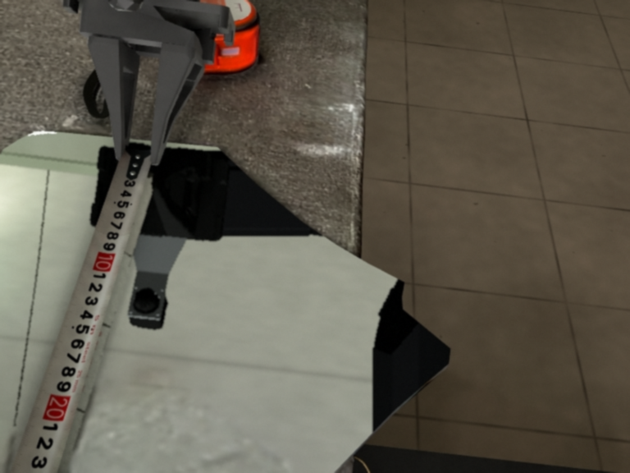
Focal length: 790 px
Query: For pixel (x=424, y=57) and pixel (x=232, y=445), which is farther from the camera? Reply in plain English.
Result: Probably pixel (x=424, y=57).
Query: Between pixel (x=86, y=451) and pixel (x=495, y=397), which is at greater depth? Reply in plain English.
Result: I'd go with pixel (x=495, y=397).
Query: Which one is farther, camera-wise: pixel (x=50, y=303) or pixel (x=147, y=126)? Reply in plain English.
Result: That's pixel (x=147, y=126).
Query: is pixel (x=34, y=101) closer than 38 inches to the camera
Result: Yes.
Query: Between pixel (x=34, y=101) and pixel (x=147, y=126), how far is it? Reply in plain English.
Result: About 3.4 inches apart.
